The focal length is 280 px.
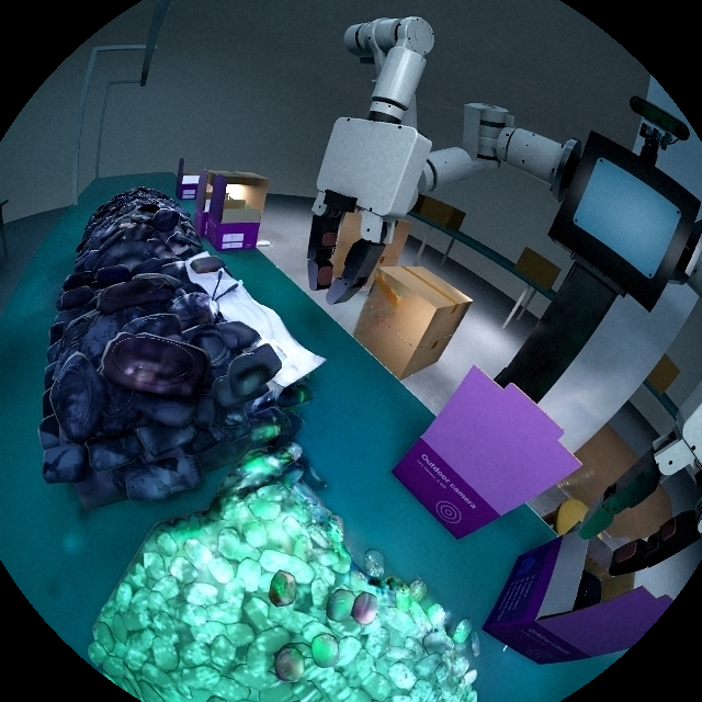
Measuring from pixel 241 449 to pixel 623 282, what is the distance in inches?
30.46

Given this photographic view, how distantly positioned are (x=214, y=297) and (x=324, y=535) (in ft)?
1.376

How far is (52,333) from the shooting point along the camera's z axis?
292 millimetres

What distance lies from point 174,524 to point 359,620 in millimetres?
267

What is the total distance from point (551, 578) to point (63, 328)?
2.896 feet

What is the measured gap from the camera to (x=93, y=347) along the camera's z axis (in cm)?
26.7

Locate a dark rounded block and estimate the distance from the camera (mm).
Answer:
(75, 298), 342 mm

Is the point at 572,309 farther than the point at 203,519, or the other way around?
the point at 572,309

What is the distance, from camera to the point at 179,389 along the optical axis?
27.2cm

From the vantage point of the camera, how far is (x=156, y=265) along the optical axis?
47.3 centimetres

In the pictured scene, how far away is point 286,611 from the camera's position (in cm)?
20.6

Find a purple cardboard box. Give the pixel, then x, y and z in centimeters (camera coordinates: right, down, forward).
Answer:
[480,460], at (17.0, 14.3, 32.3)

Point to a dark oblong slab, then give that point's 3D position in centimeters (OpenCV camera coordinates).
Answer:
(136,357), at (-25.2, 0.7, 26.4)

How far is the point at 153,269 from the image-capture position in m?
0.469

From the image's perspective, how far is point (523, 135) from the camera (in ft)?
1.418

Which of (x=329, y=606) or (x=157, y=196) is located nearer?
(x=329, y=606)

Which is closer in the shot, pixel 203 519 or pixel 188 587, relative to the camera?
pixel 188 587

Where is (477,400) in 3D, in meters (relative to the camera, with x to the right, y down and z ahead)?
(0.149, 0.058, 0.304)

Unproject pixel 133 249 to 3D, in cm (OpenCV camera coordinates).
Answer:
(-68.8, -32.1, 66.2)

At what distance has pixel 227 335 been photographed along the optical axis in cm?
36.9
